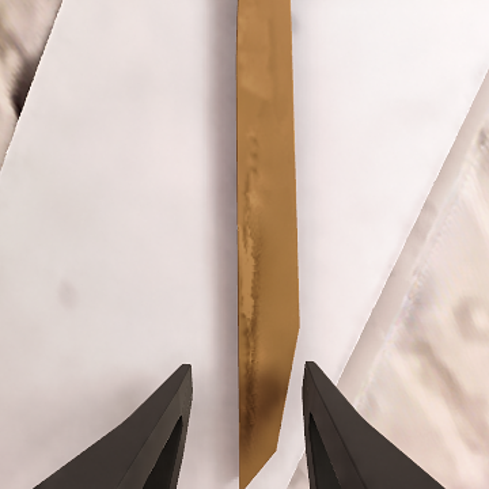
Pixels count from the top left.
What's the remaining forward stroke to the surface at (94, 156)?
0.034 metres
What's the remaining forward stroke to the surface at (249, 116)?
0.030 metres
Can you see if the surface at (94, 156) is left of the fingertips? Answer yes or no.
yes
